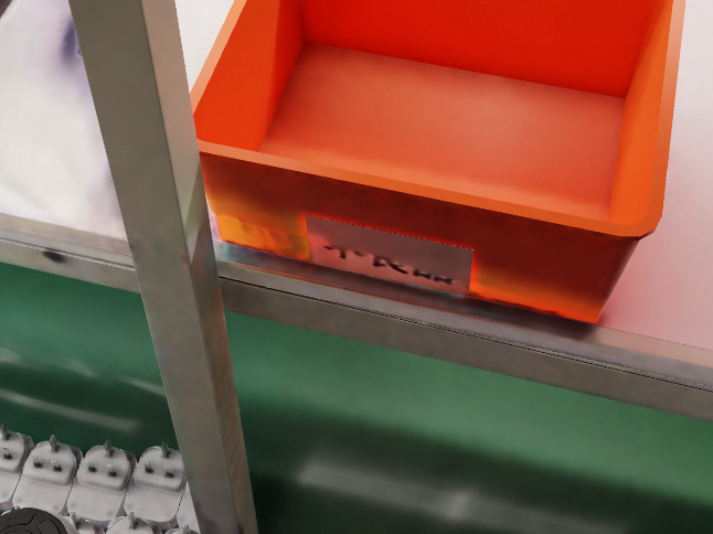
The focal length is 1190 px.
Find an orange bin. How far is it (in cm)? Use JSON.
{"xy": [477, 174], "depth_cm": 82.4}
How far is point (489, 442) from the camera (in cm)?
129.1
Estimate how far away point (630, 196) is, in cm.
72.9
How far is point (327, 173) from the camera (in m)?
0.685
